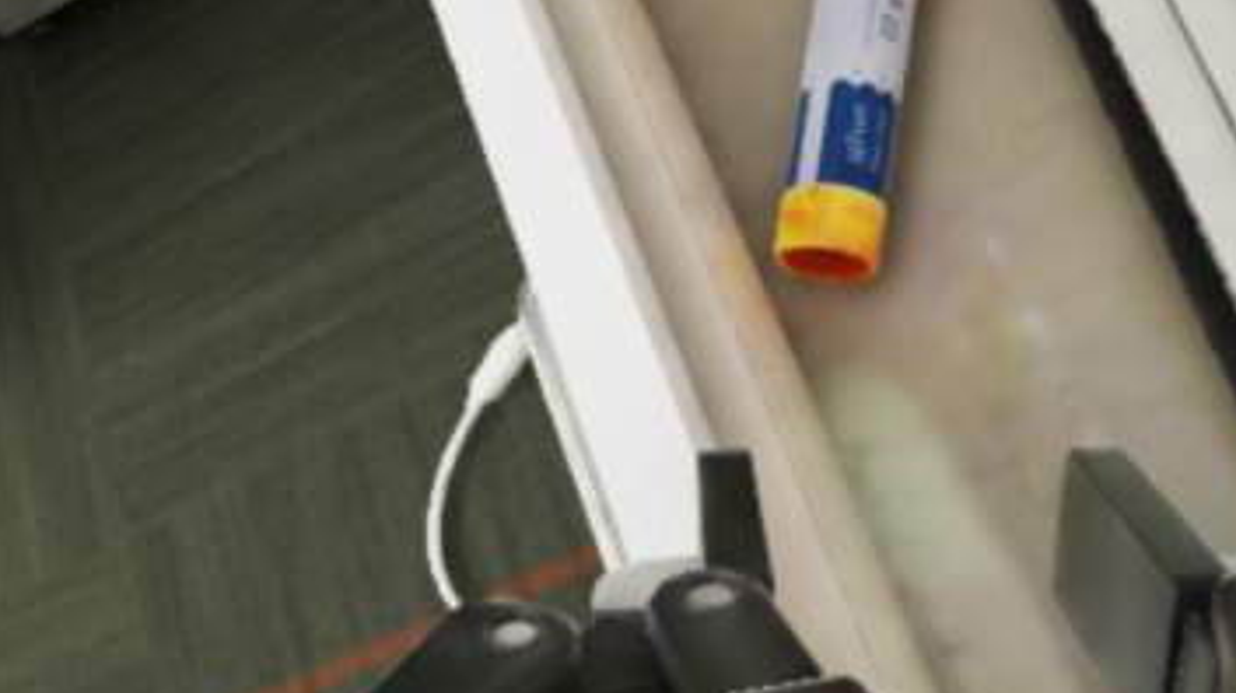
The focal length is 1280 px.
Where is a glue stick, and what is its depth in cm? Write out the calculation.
Location: (842, 201)
Endpoints: (798, 117), (895, 131)
Apparent size = sqrt((895 - 798)^2 + (131 - 117)^2) = 98 px
Physical size: about 2.5 cm
Distance from the camera = focal length * physical size / apparent size = 1280 * 2.5 / 98 = 32.7 cm
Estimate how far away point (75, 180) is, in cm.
143.3
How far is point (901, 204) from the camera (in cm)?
34.6
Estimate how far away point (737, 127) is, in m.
0.368
